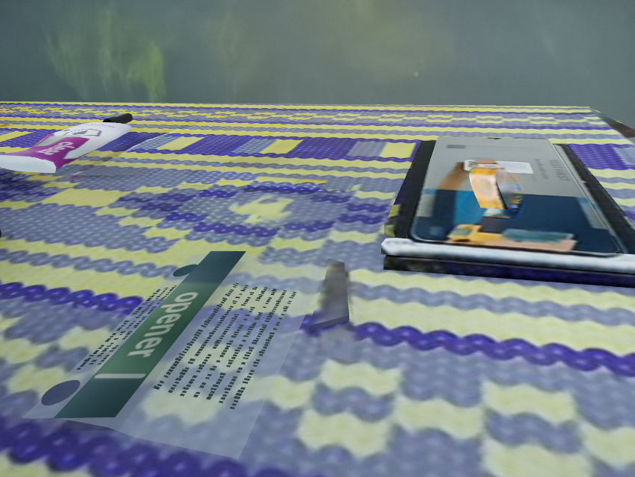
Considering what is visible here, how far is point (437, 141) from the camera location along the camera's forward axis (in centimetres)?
31.0

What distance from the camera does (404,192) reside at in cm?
23.9

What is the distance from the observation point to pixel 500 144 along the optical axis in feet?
0.982

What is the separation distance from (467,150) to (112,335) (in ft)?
0.731

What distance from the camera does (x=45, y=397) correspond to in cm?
12.1

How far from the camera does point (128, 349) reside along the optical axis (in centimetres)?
13.4

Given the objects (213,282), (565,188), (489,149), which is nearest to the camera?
(213,282)

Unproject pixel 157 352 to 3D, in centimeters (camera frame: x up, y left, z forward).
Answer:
(-3.1, 4.3, 13.2)

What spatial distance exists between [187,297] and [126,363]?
3.3 centimetres

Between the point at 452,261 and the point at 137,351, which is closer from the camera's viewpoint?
the point at 137,351

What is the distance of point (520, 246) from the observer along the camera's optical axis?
175 millimetres

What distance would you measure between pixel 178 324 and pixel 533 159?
0.702 ft

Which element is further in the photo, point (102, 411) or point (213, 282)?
point (213, 282)

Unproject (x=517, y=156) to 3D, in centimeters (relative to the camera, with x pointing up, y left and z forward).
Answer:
(4.6, -11.2, 27.6)

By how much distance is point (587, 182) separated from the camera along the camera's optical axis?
0.244 metres

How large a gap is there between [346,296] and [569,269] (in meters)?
0.077

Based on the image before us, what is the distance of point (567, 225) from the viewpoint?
190 millimetres

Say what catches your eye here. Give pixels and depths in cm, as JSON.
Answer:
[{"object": "display", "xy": [471, 209], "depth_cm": 20.7}, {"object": "clear plastic packet", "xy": [202, 371], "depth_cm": 12.9}]
